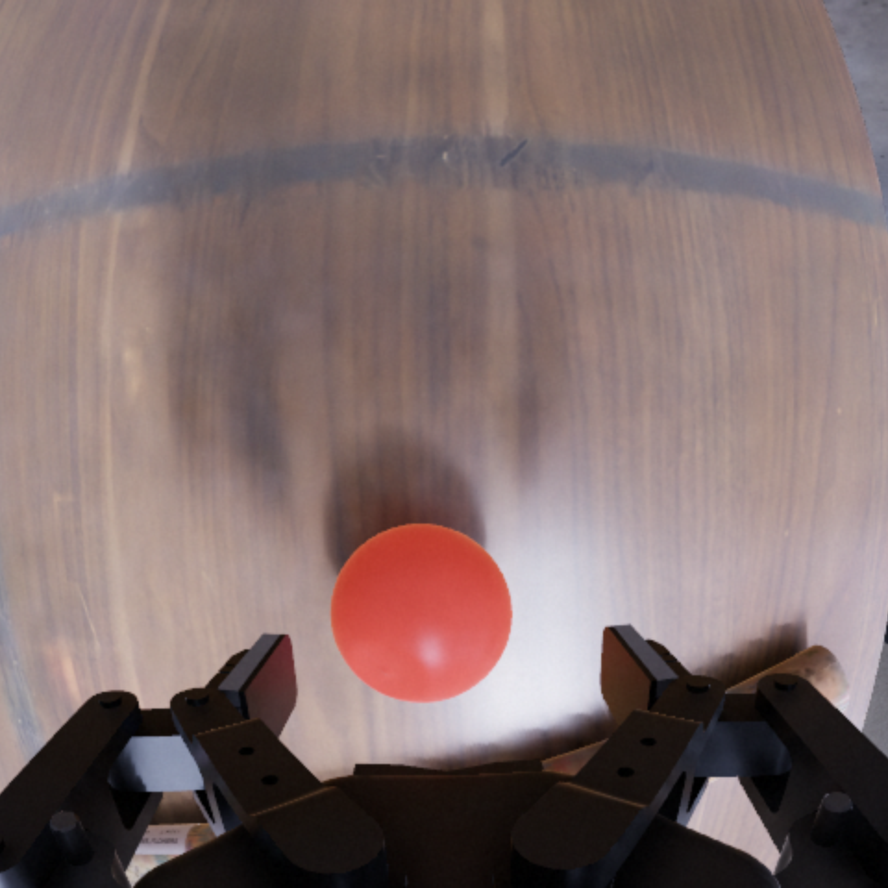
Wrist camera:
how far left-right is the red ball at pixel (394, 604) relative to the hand left 15 mm
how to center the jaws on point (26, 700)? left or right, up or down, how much left 228 mm, down 81 mm
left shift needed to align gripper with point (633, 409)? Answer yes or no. no
